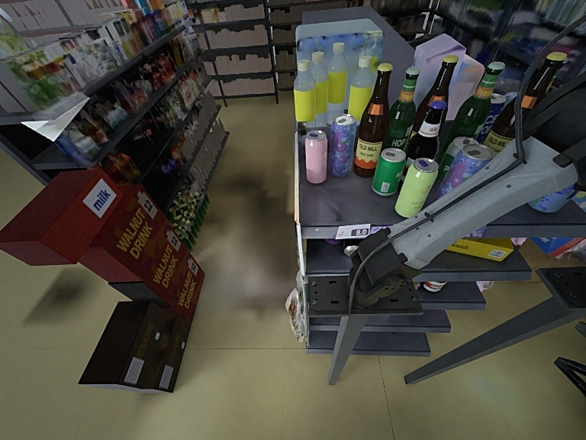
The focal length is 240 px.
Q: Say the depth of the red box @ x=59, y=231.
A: 90.7 centimetres
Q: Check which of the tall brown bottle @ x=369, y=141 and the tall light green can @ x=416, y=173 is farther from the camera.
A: the tall brown bottle
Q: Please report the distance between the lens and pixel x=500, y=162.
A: 27.3 centimetres
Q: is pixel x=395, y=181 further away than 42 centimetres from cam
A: yes
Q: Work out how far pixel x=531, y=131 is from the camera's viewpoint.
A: 25.6 centimetres
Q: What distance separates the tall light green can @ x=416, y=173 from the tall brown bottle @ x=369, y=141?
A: 16.5 centimetres
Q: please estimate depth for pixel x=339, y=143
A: 63.0 centimetres
